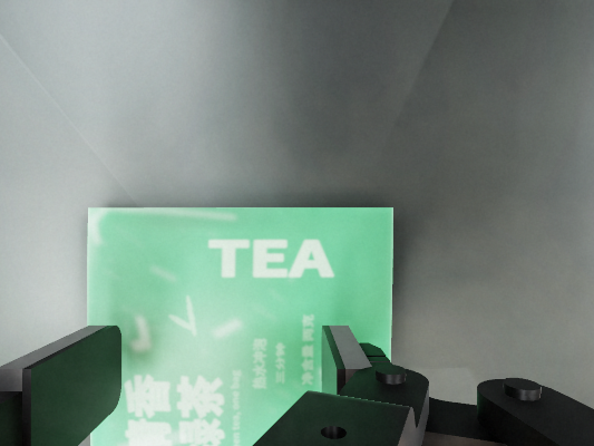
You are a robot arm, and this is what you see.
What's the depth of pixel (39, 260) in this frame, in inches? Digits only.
5.1

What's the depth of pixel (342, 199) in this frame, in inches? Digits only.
5.1

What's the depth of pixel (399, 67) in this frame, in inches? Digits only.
5.1

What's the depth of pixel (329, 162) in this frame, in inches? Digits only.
5.1

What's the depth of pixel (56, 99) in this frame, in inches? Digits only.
5.1

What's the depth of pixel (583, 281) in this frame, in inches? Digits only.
4.9

